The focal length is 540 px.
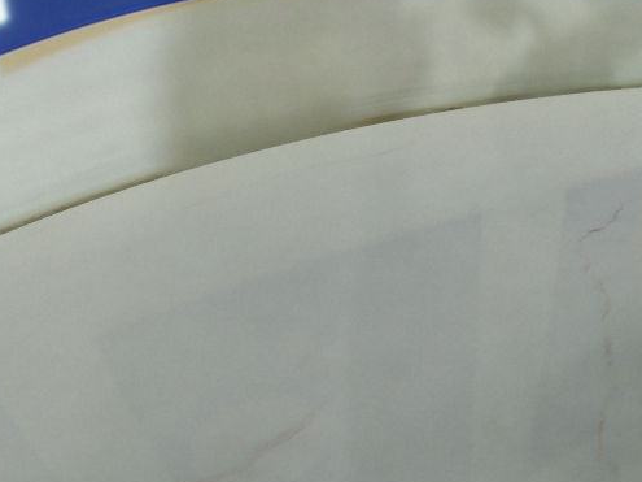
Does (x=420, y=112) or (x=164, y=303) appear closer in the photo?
(x=164, y=303)

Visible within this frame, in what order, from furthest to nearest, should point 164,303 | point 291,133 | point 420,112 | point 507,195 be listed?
point 420,112, point 291,133, point 507,195, point 164,303

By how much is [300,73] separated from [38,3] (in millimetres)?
220

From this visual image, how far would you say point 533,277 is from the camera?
0.790 feet

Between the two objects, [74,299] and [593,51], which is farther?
[593,51]

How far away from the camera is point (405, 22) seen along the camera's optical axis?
1.447ft

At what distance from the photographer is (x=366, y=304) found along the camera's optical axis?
0.241 metres

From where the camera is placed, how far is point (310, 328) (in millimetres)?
232

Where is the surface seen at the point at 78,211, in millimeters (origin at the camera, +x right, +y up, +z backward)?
(-190, 27, -392)

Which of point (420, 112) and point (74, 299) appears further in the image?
point (420, 112)

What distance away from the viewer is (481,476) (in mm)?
153

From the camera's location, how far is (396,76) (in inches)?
18.22

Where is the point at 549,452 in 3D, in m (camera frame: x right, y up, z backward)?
(0.074, -0.070, -0.156)

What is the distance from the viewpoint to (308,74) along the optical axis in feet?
1.435

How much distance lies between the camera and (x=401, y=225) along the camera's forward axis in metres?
0.299

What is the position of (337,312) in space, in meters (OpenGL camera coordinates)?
(0.007, -0.032, -0.239)

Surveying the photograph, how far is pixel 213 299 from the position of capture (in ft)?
0.859

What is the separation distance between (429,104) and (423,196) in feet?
0.633

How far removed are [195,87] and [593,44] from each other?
1.354 feet

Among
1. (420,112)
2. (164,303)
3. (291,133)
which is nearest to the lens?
(164,303)

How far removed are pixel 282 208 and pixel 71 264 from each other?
140mm

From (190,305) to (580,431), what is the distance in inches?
7.34

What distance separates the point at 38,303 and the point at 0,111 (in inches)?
6.89
